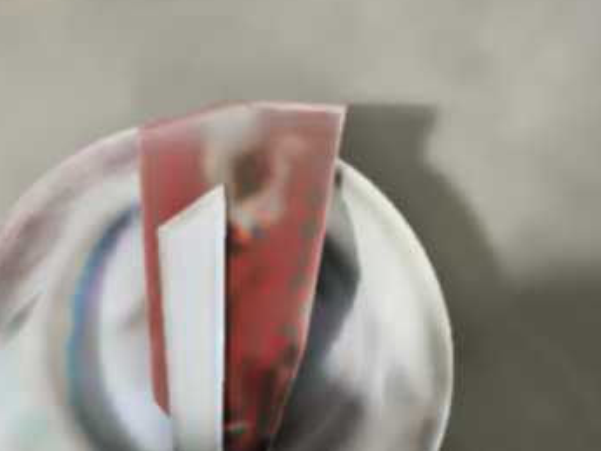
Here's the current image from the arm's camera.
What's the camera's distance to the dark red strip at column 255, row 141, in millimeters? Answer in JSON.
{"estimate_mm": 163}
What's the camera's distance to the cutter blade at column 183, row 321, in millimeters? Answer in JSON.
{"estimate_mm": 182}
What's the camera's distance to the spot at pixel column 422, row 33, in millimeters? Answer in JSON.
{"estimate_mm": 215}
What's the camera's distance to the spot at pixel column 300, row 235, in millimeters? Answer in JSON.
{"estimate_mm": 173}
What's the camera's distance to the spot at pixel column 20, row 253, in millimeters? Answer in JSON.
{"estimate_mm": 173}
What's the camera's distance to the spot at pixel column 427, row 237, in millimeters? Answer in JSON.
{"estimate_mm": 215}
